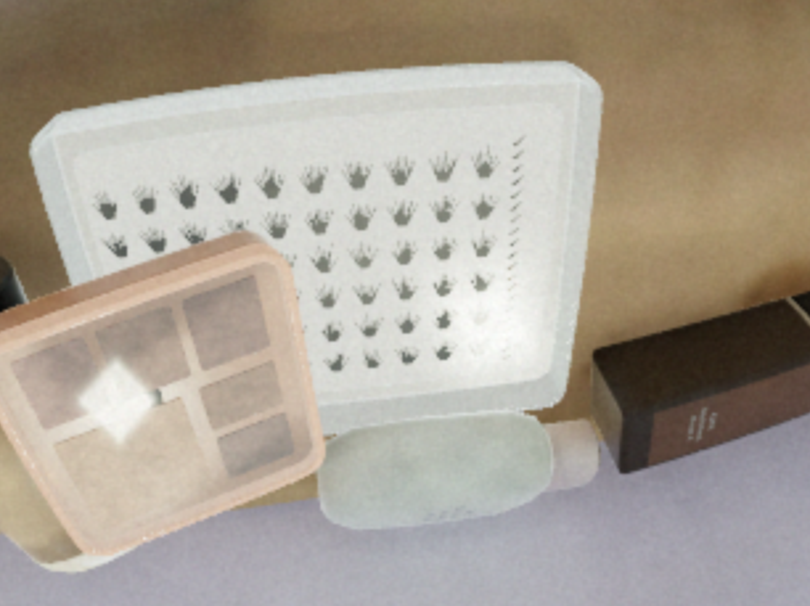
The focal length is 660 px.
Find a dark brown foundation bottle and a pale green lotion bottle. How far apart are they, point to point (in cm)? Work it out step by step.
Dark brown foundation bottle: at (784, 361), depth ≈ 18.1 cm
Pale green lotion bottle: at (382, 496), depth ≈ 17.3 cm
Offset in the image plane ≈ 13.0 cm
Depth offset = 18.1 - 17.3 = 0.8 cm
Straight-line distance = sqrt(offset in the image plane^2 + depth offset^2) = sqrt(13.0^2 + 0.8^2) = 13.0 cm
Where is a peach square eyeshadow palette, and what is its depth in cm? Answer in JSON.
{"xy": [176, 342], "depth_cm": 13.9}
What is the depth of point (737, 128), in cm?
16.7
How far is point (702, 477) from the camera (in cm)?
21.4
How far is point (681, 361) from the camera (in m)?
0.19
